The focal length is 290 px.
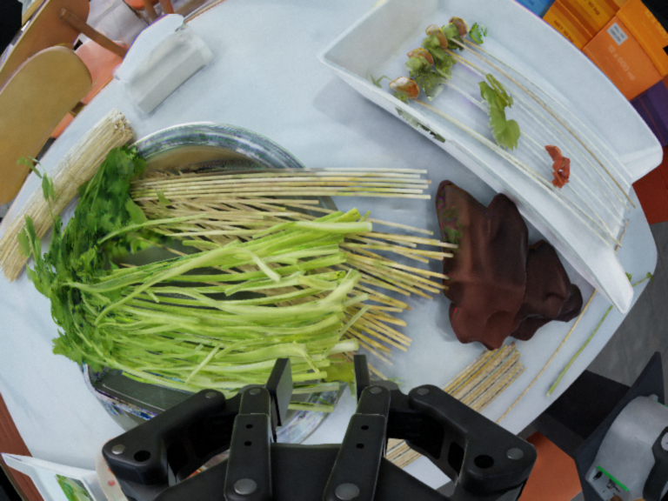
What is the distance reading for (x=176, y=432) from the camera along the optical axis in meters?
0.081

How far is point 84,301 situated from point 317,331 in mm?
257

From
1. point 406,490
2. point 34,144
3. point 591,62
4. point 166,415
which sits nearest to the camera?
point 406,490

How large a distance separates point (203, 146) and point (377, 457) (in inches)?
13.00

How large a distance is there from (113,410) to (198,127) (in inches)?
14.69

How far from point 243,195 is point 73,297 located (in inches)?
9.36

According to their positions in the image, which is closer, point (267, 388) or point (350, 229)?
point (267, 388)

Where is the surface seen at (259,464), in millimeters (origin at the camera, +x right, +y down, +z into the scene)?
(-20, 58, 62)

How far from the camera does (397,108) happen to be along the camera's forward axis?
217 mm

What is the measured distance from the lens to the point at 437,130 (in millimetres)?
205

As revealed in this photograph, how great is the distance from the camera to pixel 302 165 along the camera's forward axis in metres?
0.275

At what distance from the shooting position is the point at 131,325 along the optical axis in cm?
22.2

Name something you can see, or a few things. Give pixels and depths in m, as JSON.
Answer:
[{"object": "thin stick", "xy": [177, 177], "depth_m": 0.285}, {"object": "green stalk", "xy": [237, 333], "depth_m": 0.216}, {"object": "skewers", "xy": [263, 219], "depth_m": 0.273}]

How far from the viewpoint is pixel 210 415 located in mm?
98

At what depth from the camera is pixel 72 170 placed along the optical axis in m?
0.250

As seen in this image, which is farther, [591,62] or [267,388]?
[591,62]

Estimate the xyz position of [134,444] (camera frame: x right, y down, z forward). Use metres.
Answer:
(-0.065, 0.063, 0.065)

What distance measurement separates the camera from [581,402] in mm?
355
